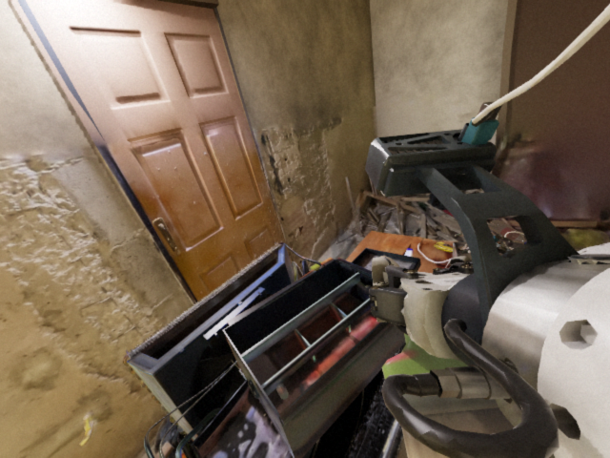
Between the dark open box at [334, 322] and the brown door at [210, 210], the nearer to the camera turns out to be the dark open box.
From the lens, the point at [273, 49] is about 1602 millimetres away.
The distance between the lens and the point at [108, 371] is 1001 millimetres.
The scene depth at the point at [2, 287] is 707 millimetres.
In the depth comparison of the point at [127, 175] and the point at [373, 320], the closer one is the point at [373, 320].
The point at [239, 401] appears at a camera distance of 317 millimetres.
The distance from the camera to the point at [364, 317] is 397 millimetres.
The distance from the brown door at [210, 210] to the dark open box at [334, 322] is 1198 millimetres.
